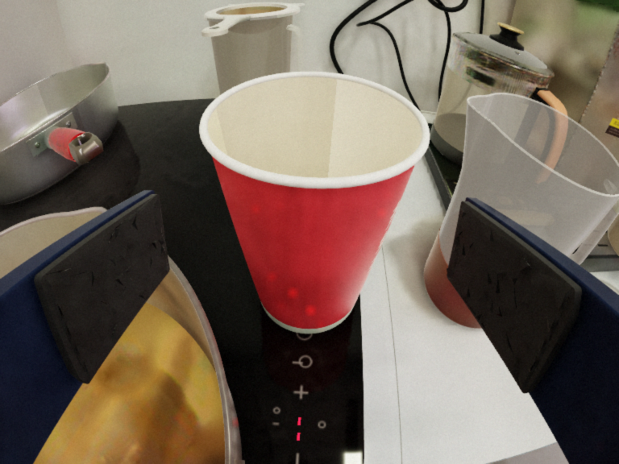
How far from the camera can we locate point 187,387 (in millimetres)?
156

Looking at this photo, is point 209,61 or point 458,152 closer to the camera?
point 458,152

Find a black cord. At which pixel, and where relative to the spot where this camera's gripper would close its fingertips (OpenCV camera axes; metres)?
[399,60], offset (0.157, -0.301, 0.399)

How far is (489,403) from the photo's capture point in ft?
0.807

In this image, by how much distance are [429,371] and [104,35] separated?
0.780 metres

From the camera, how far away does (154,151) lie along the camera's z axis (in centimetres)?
32.4

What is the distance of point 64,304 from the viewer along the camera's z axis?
0.045 meters

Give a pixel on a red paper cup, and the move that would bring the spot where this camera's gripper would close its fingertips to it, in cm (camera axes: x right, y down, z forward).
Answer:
[295,151], offset (-0.8, -4.7, 8.6)

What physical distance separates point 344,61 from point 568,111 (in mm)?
400

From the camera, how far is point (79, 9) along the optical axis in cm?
41.8

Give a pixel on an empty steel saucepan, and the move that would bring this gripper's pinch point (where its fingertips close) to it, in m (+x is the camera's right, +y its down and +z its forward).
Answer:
(72,125), offset (-0.250, -0.114, 0.172)

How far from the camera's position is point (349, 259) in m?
0.129

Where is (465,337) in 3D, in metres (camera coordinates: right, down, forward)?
(0.162, 0.110, 0.295)

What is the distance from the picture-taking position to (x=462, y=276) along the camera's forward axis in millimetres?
83

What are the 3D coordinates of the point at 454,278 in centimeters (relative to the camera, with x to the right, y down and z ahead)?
(4.3, 1.4, 8.8)

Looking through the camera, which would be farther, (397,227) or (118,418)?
(397,227)

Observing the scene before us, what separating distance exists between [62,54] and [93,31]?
0.091 metres

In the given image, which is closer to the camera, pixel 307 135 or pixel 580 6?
pixel 307 135

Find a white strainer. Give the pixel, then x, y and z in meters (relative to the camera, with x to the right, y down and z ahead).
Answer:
[246,10], at (-0.103, -0.362, 0.430)

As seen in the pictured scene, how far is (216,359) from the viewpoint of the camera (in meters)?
0.102

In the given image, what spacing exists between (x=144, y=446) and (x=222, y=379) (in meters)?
0.095
